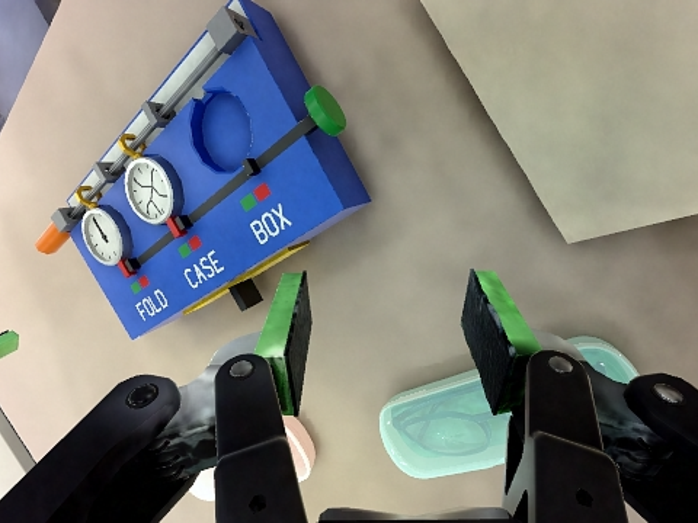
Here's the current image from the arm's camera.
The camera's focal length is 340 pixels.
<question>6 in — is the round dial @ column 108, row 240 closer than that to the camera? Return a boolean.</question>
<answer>False</answer>
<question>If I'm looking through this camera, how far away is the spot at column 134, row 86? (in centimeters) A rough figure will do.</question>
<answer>29 cm.</answer>
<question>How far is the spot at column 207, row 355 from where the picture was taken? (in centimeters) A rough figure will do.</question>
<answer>34 cm.</answer>
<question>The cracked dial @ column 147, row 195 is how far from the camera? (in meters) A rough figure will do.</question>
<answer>0.25 m.</answer>
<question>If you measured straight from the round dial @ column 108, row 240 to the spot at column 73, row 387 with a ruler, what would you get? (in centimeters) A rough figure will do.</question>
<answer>32 cm.</answer>
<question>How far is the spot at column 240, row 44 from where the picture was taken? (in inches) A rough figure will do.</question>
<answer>8 in.</answer>
